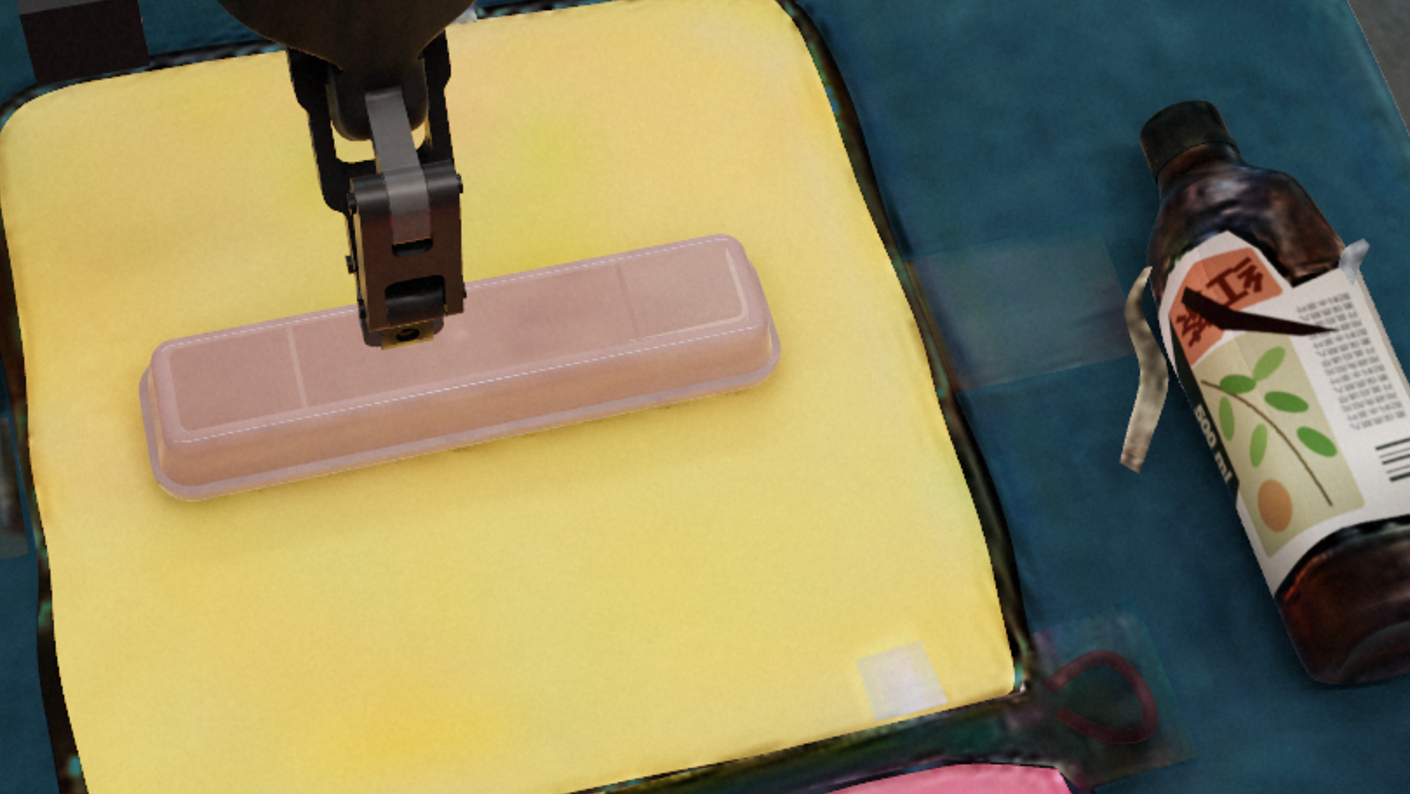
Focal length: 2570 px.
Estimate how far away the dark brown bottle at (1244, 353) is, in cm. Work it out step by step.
Actual size ≈ 17.8 cm
Edges: (1169, 162), (1372, 680)
Size in pixels = √((1372 - 1169)² + (680 - 162)²) = 556 px
Distance = focal length · actual size / size in pixels = 2570 · 17.8 / 556 = 82.3 cm
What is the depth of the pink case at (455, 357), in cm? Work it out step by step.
Actual size ≈ 19.3 cm
Edges: (153, 418), (760, 297)
Size in pixels = √((760 - 153)² + (418 - 297)²) = 619 px
Distance = focal length · actual size / size in pixels = 2570 · 19.3 / 619 = 80.1 cm
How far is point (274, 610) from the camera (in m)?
0.78
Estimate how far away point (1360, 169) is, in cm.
89.6
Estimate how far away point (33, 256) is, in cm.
84.8
